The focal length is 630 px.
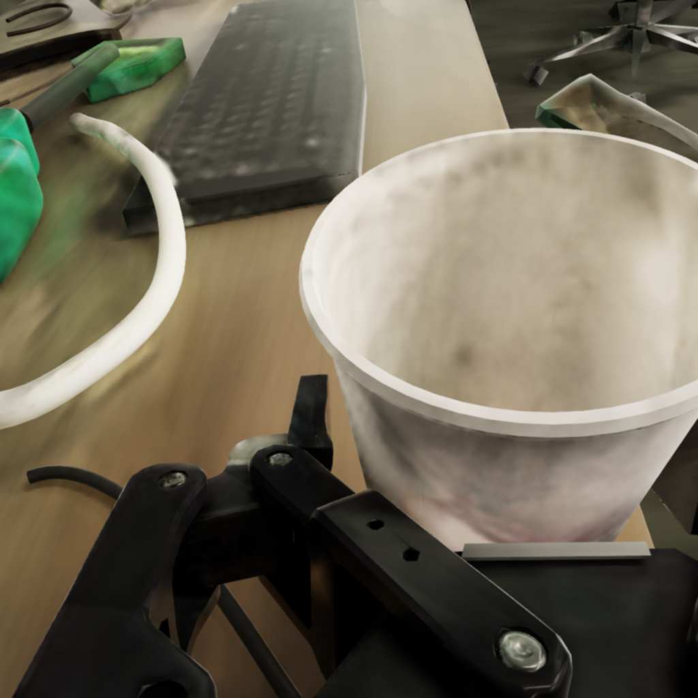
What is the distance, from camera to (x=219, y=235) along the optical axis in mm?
351

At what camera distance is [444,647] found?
2.90 inches

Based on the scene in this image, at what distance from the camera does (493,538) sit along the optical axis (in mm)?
113

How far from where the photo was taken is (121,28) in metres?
0.735

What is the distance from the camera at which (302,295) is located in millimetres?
110

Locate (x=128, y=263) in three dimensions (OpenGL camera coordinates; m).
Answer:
(-0.118, 0.046, -0.339)

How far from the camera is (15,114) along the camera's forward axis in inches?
15.77

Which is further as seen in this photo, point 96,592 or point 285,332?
point 285,332

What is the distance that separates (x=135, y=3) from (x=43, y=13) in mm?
165

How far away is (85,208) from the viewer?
1.293 ft

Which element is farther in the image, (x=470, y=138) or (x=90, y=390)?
(x=90, y=390)

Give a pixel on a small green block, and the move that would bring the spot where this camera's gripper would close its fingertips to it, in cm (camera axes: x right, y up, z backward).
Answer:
(116, 80), offset (-23.1, 24.1, -37.0)

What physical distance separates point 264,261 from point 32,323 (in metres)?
0.116

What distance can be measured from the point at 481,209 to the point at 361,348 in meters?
0.046

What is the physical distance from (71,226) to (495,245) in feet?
0.983

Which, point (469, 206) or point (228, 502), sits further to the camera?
point (469, 206)

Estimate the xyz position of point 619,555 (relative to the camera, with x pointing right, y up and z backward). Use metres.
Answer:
(0.040, -0.030, -0.093)

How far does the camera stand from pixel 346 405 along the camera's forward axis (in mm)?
123
